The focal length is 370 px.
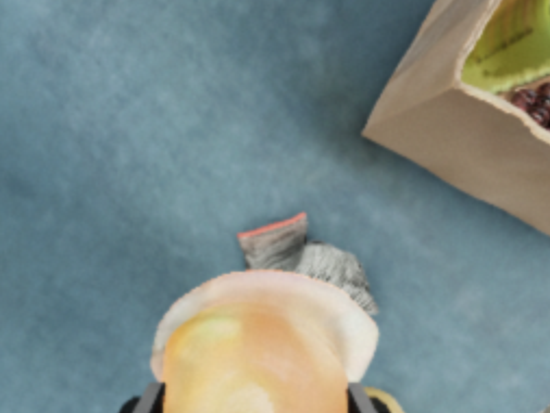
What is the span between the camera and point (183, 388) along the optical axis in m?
0.107

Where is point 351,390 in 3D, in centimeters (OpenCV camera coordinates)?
(2.6, 6.5, 11.8)

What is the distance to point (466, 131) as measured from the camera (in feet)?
0.829

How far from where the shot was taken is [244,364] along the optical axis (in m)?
0.104

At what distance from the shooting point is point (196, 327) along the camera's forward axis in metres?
0.127

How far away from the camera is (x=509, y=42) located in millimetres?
253

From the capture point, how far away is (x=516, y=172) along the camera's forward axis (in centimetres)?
27.7

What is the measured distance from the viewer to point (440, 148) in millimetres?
300

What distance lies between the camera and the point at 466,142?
0.883 feet

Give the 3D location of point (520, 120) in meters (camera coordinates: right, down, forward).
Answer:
(0.122, -0.038, 0.205)

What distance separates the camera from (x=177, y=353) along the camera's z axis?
0.406 ft
